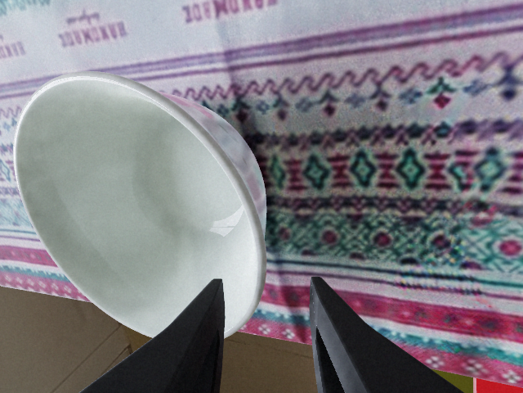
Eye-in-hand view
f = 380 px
**Question:** What direction, left or right, puts the gripper in line with the white bowl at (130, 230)? Return JSON.
**Answer:** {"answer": "left"}

**Question:** Hey, is the surface at (209, 273) within 0.086 m of your fingertips right now? Return JSON.
**Answer:** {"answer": true}

**Question:** Distance and direction, both horizontal and vertical, from the gripper's aim to the surface at (74, 80) in meters? Return JSON. Positive means right and down.
**Answer:** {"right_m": -0.058, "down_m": -0.059}

**Question:** If I want the fingers aimed exactly at the surface at (67, 169), how do I shift them without going forward in meters? Return JSON. Positive means right and down.
**Answer:** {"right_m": -0.083, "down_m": -0.017}

**Question:** Still short of the white bowl after the jaws advance 0.03 m straight ahead? Return JSON.
**Answer:** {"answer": true}

